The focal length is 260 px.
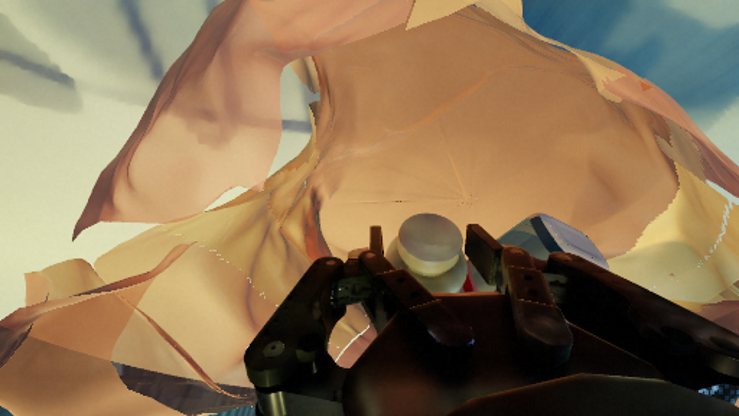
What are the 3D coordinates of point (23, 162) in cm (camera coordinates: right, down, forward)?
(-22.0, -2.9, 16.3)

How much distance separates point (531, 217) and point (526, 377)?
0.446 ft

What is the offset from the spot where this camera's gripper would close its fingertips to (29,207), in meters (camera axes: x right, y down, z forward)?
(-0.290, -0.020, 0.021)

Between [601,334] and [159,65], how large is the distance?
22.3cm

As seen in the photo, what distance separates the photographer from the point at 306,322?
0.080 m

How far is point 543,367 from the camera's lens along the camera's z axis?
66 millimetres

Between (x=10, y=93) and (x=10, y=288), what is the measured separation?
0.982ft

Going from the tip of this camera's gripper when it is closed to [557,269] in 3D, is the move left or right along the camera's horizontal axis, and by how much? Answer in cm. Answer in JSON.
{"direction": "right", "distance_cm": 4.7}

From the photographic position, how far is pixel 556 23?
0.354ft

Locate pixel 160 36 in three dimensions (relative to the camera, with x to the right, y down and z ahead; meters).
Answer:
(-0.093, -0.076, 0.114)

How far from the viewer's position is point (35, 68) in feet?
0.406

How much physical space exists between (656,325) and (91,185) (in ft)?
0.976

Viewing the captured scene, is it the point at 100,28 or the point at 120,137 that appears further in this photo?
the point at 120,137

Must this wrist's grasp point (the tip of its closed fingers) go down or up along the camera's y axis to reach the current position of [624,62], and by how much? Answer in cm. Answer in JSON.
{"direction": "up", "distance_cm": 8.6}

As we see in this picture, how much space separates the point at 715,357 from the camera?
67 millimetres

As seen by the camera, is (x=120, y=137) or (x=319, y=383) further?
(x=120, y=137)

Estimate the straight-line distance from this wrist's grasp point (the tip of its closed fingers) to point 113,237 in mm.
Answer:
256

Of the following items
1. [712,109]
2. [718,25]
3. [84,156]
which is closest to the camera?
[718,25]

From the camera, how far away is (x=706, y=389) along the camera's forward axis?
0.218 ft

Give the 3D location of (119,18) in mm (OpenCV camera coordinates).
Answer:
(-107, -81, 109)

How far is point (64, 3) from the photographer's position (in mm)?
106

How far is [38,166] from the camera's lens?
0.542ft

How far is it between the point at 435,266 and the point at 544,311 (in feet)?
0.244

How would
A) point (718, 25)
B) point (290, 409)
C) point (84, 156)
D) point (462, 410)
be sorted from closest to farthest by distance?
point (462, 410) → point (290, 409) → point (718, 25) → point (84, 156)

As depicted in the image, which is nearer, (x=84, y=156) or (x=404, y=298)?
(x=404, y=298)

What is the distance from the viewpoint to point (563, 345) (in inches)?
2.48

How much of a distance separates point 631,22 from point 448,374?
0.156 m
